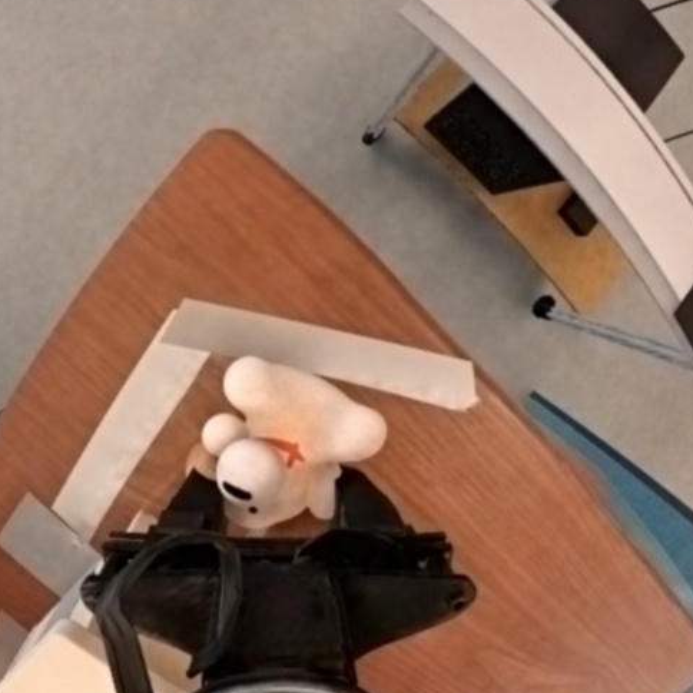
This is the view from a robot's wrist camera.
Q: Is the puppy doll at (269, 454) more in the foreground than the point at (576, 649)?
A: Yes.
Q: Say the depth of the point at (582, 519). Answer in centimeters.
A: The point at (582, 519) sits about 24.6 centimeters away.
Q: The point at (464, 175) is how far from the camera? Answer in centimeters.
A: Looks like 74.0 centimeters.
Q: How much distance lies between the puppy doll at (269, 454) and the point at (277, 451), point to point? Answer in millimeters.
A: Estimated: 6 millimeters.
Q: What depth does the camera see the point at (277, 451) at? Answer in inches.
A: Close to 5.7 inches.
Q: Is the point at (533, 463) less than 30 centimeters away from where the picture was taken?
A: Yes.
